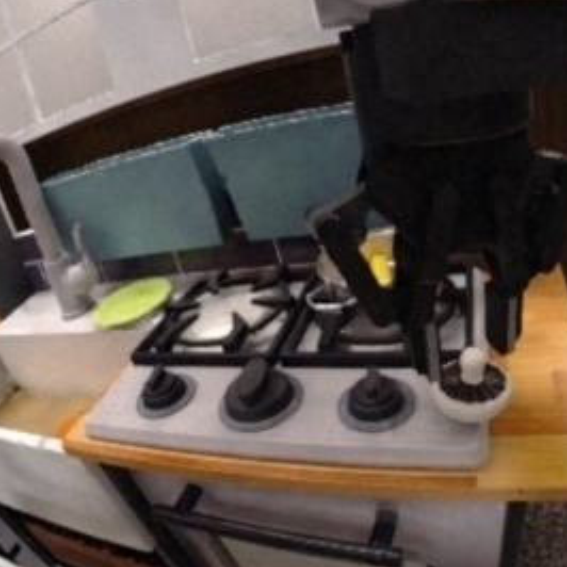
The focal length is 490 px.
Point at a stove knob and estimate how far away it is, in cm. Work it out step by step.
Position in the image: (246, 406)
Opposite edges: (232, 419), (281, 370)
Apparent span = sqrt((281 - 232)**2 + (419 - 370)**2) = 69 px
True span ~ 4.6 cm
Distance from the camera = focal length * true span / apparent span = 490 * 4.6 / 69 = 32.7 cm
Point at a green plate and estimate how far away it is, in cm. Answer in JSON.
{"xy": [128, 305], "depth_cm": 52.1}
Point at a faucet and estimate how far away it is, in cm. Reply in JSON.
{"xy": [37, 212], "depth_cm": 47.8}
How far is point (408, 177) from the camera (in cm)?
18.6
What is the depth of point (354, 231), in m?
0.197
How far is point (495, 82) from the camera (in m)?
0.108
